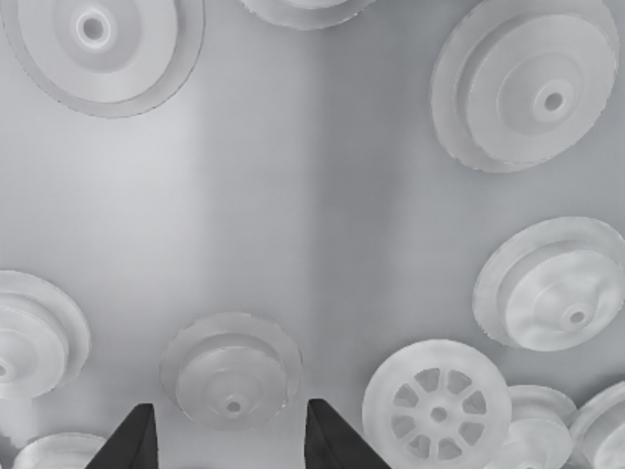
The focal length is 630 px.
For alignment with the spot at x=48, y=289, is a left correction of the hand required? Write 1 for yes and 0 for no.
=> 1
Determine the axial distance between the fingertips and the spot at x=48, y=289.
=> 0.9 centimeters
